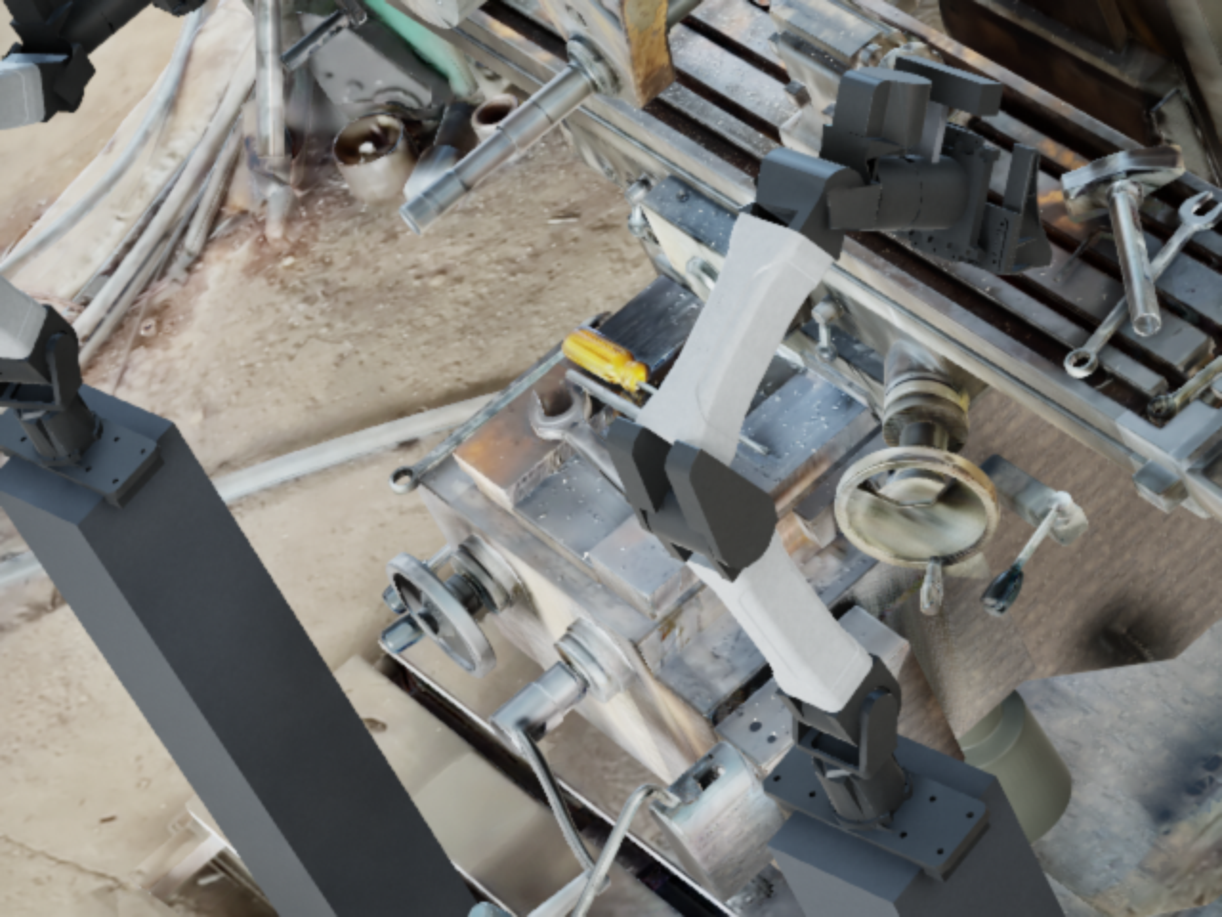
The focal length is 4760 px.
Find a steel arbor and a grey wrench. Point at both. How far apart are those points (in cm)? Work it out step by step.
Steel arbor: pixel (422, 207), depth ≈ 414.5 cm
Grey wrench: pixel (1192, 226), depth ≈ 403.5 cm
Offset in the image plane ≈ 65.7 cm
Depth offset = 414.5 - 403.5 = 11.0 cm
Distance = sqrt(offset in the image plane^2 + depth offset^2) = sqrt(65.7^2 + 11.0^2) = 66.6 cm
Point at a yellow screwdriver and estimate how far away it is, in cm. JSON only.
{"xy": [589, 350], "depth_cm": 450.2}
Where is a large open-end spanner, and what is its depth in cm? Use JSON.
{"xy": [589, 438], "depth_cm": 443.3}
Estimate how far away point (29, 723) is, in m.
5.779
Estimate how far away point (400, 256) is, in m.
6.145
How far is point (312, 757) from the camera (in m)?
4.796
